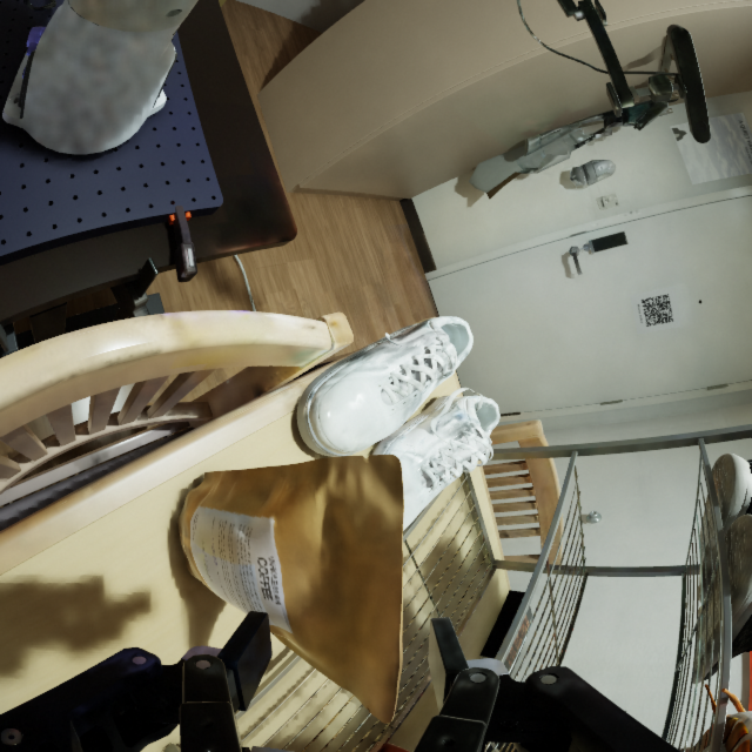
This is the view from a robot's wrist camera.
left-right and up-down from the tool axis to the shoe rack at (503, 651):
right by 12.1 cm, down by 12.0 cm
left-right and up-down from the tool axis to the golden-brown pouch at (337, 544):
left by 1.0 cm, up by 1.8 cm
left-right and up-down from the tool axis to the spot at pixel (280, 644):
left by 9.6 cm, down by 16.7 cm
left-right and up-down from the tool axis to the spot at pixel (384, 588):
right by 1.5 cm, up by 0.0 cm
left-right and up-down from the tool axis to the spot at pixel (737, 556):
right by 33.3 cm, down by 5.2 cm
